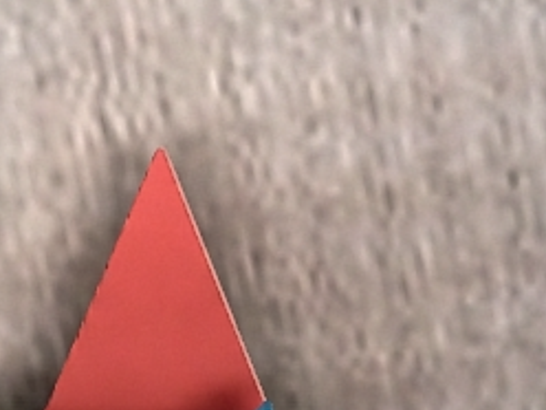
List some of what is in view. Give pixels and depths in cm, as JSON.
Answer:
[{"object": "large red triangle", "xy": [179, 342], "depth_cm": 17.7}]

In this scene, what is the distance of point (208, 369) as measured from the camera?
17.7 cm

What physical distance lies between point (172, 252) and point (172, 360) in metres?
0.013

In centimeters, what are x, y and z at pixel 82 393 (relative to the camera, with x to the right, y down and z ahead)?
(-2.2, 2.2, 17.7)

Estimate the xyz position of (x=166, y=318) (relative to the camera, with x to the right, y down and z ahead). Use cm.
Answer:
(-1.3, 1.3, 17.7)

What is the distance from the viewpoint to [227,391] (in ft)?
0.582

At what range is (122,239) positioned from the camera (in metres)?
0.176

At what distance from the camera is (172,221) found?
0.577 ft

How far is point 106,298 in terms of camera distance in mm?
176

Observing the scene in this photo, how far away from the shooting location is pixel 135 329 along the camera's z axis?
0.177m

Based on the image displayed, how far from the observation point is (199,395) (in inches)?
6.99

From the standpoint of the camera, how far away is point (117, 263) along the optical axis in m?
0.176
